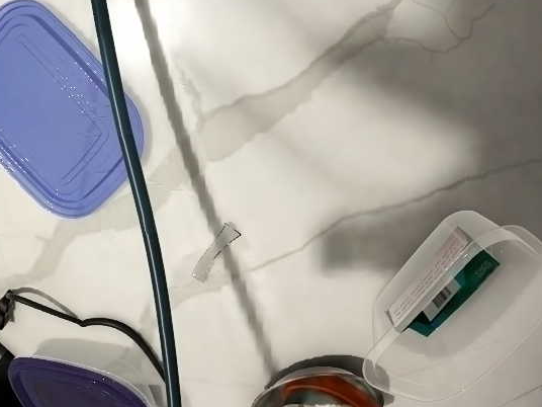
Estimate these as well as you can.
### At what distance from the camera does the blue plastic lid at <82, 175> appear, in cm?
Around 24.4 centimetres.

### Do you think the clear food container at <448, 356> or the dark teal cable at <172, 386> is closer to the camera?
The dark teal cable is nearer the lens.

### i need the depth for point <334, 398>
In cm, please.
Point <334, 398> sits about 29.7 centimetres away.

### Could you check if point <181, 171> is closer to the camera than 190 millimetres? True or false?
False

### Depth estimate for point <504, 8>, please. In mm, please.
197 millimetres.

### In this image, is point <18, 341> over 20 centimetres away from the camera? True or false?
True

